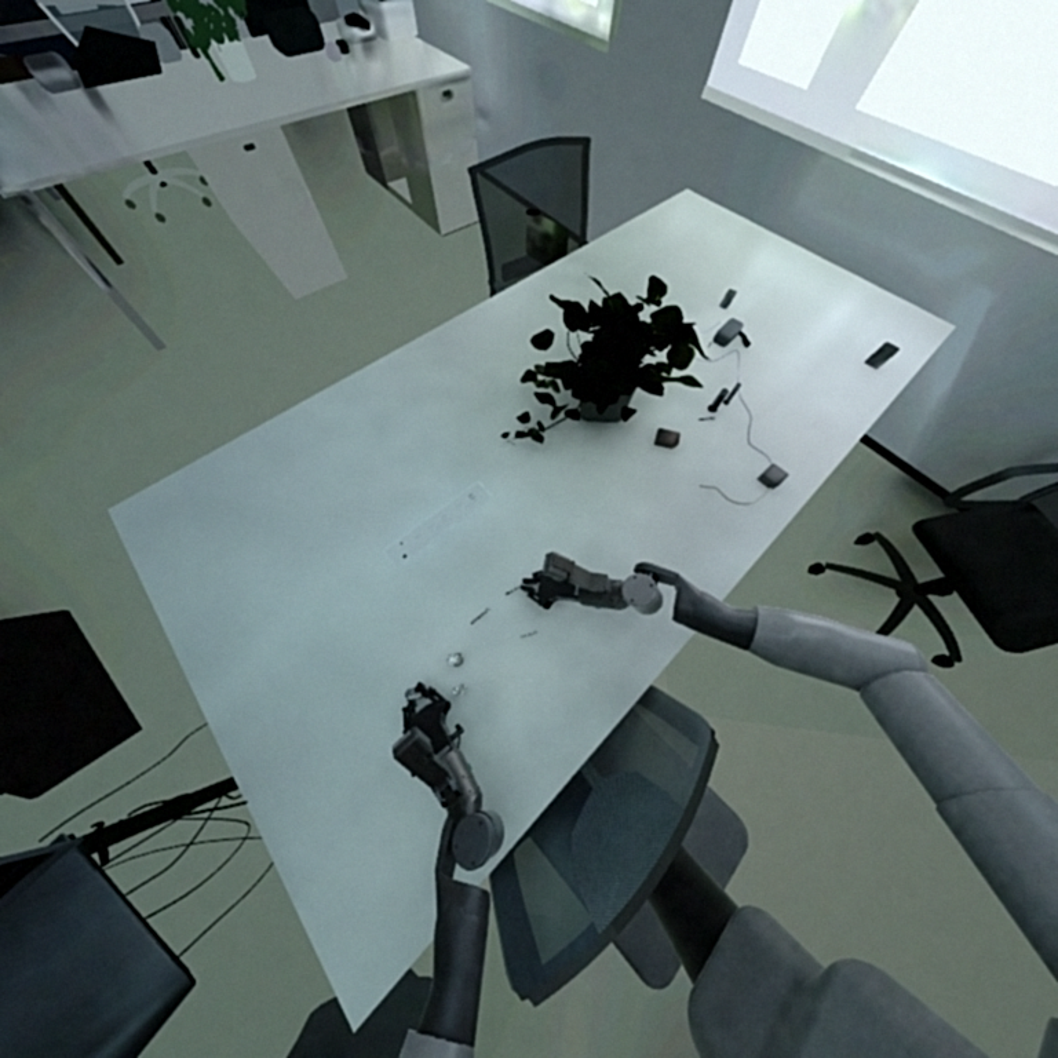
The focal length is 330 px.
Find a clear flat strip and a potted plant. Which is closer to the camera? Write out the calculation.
Clear flat strip: at (434, 521), depth ≈ 82.4 cm
Potted plant: at (595, 375), depth ≈ 73.4 cm
Depths: 73.4 < 82.4
Closer to the camera: potted plant
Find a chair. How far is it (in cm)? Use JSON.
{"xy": [1000, 582], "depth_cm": 105.7}
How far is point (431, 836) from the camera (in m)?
0.591
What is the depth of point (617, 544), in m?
0.813
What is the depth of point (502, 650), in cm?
71.4
